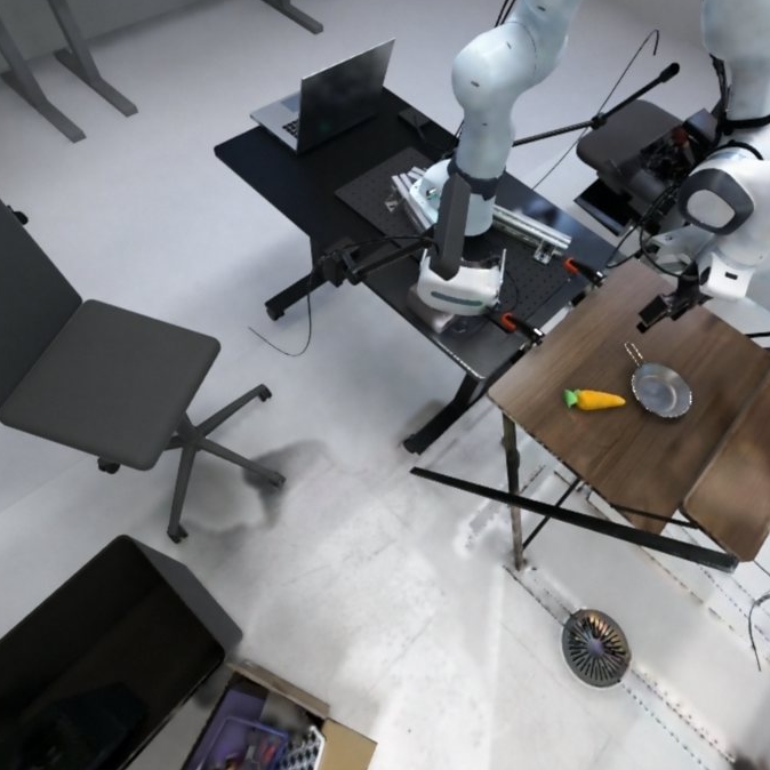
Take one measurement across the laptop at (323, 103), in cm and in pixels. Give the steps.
Physical size ≈ 36.8 cm
Edge pixels: (268, 132), (387, 71)
Size in pixels = √((387 − 268)² + (132 − 71)²) = 134 px
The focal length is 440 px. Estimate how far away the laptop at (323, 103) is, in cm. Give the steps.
Distance = focal length × physical size ÷ size in pixels = 440 × 36.8 ÷ 134 = 120.8 cm
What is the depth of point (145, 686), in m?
1.26
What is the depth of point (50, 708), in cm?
97.3
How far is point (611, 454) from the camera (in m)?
0.94
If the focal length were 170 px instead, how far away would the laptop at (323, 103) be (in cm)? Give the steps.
Distance = focal length × physical size ÷ size in pixels = 170 × 36.8 ÷ 134 = 46.7 cm
